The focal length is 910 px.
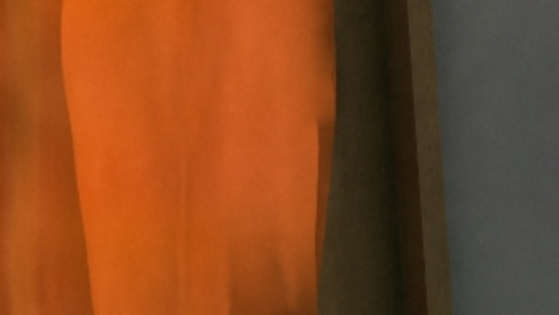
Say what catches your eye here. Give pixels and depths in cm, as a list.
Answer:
- wooden tray (404, 25): 28.5 cm

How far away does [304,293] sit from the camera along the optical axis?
0.12 meters

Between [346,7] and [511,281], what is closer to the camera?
[346,7]

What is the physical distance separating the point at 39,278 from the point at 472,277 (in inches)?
5.69

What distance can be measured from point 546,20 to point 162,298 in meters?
0.20

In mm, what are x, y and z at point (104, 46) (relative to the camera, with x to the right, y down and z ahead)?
(-36, -23, 186)

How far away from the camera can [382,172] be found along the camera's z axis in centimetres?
29.6

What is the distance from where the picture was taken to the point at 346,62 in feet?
0.96

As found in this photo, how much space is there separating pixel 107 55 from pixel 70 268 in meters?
0.09

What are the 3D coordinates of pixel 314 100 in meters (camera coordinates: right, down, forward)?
(0.005, -0.008, 0.130)

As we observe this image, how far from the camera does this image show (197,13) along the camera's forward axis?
15.7cm

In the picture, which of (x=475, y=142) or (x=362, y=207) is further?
(x=475, y=142)

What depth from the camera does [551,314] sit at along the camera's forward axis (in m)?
0.32

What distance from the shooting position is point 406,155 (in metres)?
0.29

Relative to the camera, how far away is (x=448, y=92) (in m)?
0.31

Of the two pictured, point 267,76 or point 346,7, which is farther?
point 346,7

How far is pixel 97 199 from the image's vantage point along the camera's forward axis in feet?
0.61
